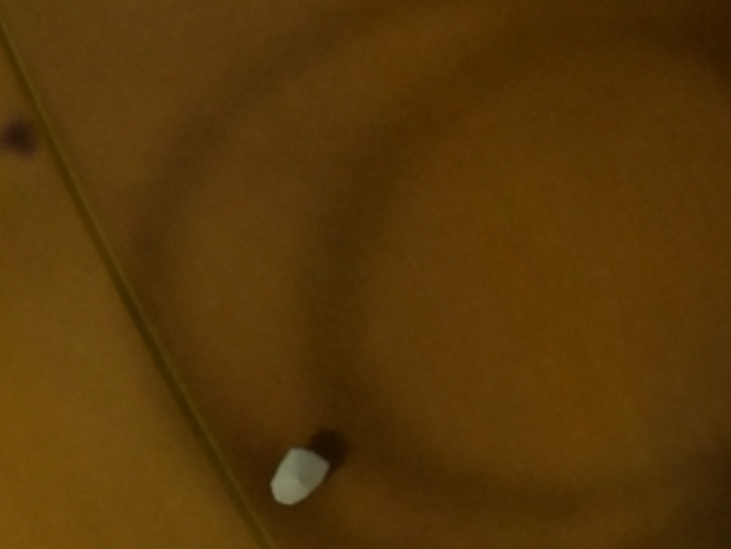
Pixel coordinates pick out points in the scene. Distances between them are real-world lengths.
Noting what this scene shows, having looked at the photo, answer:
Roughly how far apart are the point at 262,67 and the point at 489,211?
0.052m

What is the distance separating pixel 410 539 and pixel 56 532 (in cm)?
6.9

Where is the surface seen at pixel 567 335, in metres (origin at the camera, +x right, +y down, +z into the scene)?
(0.040, 0.011, 0.118)

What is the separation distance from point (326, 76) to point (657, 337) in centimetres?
8.6

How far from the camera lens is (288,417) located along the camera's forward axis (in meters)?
0.110

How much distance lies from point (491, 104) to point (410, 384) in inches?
2.31

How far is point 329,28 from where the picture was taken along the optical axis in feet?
0.393

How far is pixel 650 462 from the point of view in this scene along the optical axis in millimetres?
117

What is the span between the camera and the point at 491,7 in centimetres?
12.5

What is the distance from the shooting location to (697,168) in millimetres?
127

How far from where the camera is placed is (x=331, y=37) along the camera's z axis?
4.70 inches

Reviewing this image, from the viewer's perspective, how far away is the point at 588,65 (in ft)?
0.414

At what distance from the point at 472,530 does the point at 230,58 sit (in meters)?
0.104

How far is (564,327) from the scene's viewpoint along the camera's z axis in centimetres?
11.8

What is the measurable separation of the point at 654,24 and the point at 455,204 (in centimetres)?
7.2

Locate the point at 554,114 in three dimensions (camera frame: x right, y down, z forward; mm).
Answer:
(40, -34, 123)

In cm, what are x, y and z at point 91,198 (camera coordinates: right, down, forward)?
(-5.2, -1.6, 11.0)

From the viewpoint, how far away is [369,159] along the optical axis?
0.117 meters
